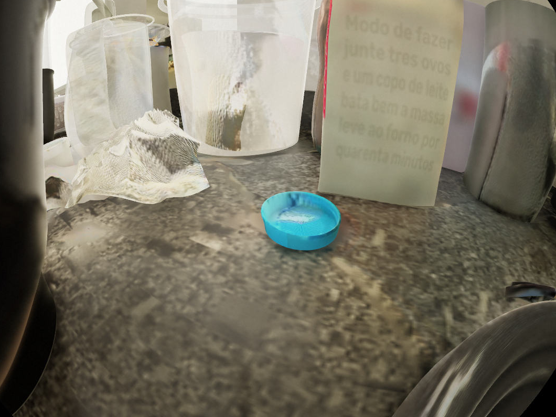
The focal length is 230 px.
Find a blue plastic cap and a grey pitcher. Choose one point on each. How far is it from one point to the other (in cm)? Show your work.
Blue plastic cap: at (300, 227), depth: about 17.3 cm
Grey pitcher: at (502, 142), depth: about 16.0 cm
Gap in the image plane: about 24.7 cm
Depth gap = 17.3 - 16.0 = 1.3 cm
Distance = sqrt(gap in the image plane^2 + depth gap^2) = sqrt(24.7^2 + 1.3^2) = 24.7 cm
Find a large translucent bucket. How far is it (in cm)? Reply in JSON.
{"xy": [231, 81], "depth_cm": 24.1}
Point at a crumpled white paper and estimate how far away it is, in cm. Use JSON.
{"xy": [132, 162], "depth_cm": 15.9}
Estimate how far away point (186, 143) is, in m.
0.166
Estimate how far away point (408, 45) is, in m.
0.135
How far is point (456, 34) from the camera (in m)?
0.114
